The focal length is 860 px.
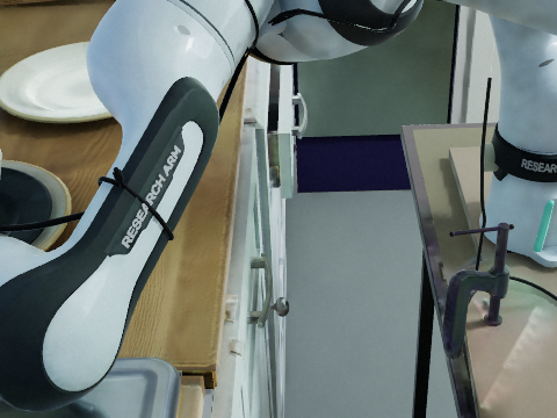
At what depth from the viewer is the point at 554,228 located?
3.494 ft

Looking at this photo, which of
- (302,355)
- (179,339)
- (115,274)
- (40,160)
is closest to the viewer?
(115,274)

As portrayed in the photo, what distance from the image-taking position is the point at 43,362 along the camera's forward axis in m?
0.520

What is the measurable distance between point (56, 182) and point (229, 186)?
0.666 feet

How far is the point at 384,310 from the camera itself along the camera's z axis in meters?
2.309

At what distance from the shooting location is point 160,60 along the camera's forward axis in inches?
24.61

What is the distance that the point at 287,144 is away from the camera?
1276 mm

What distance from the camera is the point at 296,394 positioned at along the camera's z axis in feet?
6.803

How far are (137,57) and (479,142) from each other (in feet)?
2.786

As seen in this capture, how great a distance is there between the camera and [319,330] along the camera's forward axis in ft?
7.399

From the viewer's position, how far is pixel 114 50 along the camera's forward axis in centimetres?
64.0

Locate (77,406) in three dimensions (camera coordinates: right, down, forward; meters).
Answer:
(-0.173, 0.170, 0.737)

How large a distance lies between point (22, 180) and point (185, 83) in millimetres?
459

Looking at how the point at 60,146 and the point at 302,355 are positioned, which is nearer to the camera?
the point at 60,146

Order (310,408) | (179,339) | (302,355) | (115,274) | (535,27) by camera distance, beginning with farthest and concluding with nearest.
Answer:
(302,355)
(310,408)
(535,27)
(179,339)
(115,274)

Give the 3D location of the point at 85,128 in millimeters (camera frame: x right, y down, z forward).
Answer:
(-262, -109, 1162)

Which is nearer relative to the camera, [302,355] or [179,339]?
[179,339]

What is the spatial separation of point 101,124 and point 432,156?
51.1cm

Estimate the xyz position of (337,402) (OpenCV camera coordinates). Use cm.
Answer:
(13.9, 45.8, 204.7)

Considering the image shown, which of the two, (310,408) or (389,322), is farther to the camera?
(389,322)

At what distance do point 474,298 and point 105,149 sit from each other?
50.0 cm

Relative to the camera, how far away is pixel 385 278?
242.1cm

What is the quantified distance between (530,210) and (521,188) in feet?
0.097
